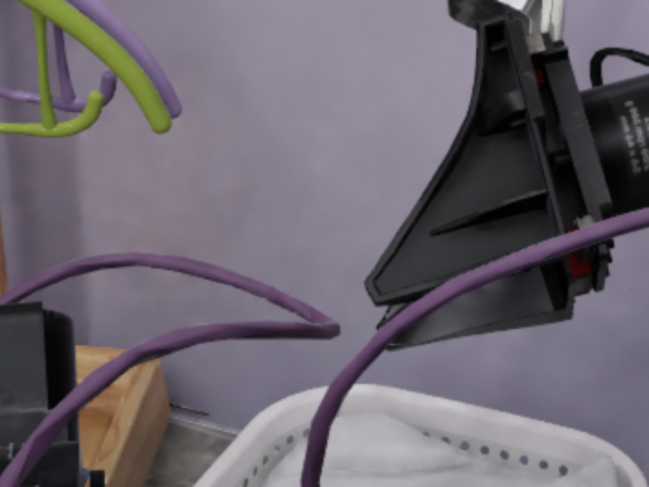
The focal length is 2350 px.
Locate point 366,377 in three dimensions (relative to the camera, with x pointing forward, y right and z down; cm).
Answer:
(146.3, 2.6, 8.4)

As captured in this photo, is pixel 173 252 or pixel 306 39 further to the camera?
pixel 173 252

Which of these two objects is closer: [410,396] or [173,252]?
[410,396]

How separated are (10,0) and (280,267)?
23.5cm

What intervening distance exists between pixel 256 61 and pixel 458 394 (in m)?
0.24

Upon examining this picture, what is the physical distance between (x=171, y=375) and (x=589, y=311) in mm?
304

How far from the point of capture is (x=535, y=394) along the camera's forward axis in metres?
1.42

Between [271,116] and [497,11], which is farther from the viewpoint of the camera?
[271,116]

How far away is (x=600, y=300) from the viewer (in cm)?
136.9

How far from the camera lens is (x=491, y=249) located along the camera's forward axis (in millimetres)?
929

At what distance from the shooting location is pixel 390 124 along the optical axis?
4.499 ft

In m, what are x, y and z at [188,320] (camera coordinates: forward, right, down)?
(1.506, -0.087, 0.049)

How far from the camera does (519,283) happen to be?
1.00 m

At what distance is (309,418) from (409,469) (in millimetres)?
82

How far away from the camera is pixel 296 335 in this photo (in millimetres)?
916

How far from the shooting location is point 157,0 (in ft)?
4.61

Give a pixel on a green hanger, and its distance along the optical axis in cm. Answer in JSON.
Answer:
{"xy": [91, 32], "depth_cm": 103.1}

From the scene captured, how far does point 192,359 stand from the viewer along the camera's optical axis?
152.0cm
